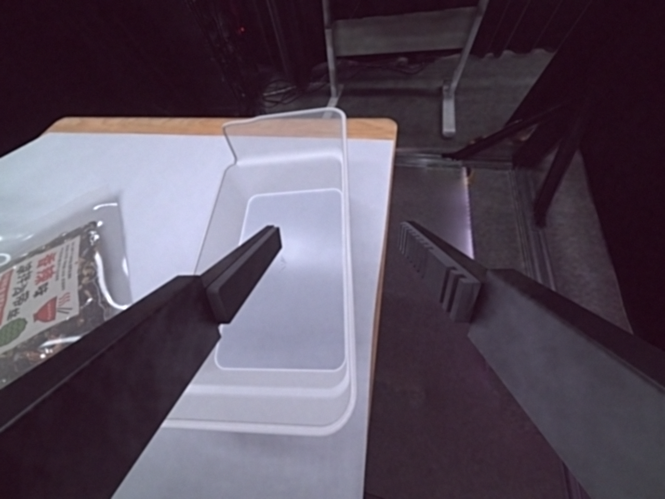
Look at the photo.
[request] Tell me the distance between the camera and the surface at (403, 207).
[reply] 99.1 centimeters
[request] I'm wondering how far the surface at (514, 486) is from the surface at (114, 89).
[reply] 253.7 centimeters
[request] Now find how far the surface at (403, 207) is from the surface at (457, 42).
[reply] 98.1 centimeters
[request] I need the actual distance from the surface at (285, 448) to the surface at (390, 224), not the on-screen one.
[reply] 90.9 centimeters
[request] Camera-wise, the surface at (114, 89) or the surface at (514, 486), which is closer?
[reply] the surface at (514, 486)
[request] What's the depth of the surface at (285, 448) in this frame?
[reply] 15.7 centimeters
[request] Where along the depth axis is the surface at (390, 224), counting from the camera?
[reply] 96.0 centimeters
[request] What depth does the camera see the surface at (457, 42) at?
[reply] 107.4 centimeters
